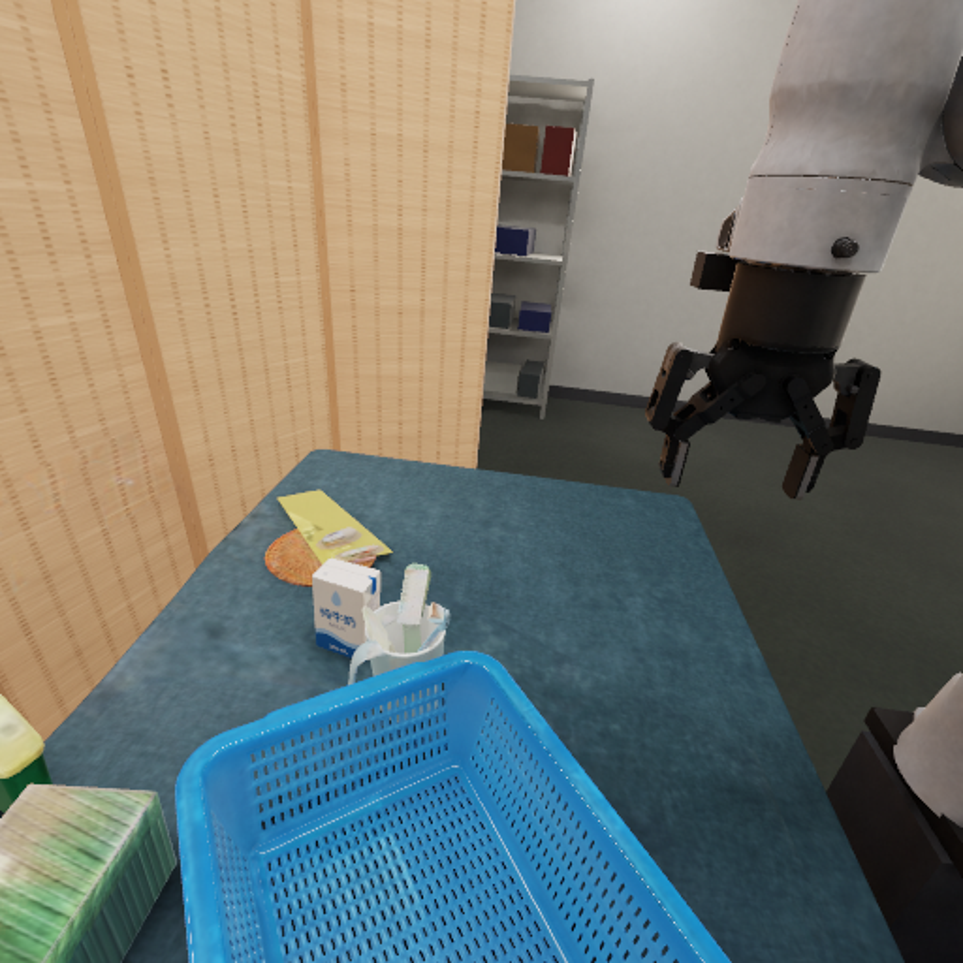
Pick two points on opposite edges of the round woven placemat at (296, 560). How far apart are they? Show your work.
Physical size ≈ 6.5 cm
Opposite edges: (275, 575), (312, 550)
Size in pixels = √((312 - 275)² + (575 - 550)²) = 45 px
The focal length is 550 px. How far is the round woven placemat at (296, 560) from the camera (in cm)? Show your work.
Distance = focal length · physical size / size in pixels = 550 · 6.5 / 45 = 79.4 cm
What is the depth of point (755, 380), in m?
0.369
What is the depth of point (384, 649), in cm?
53.0
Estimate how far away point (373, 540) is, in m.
0.847
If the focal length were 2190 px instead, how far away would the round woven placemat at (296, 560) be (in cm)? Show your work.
Distance = focal length · physical size / size in pixels = 2190 · 6.5 / 45 = 316.3 cm
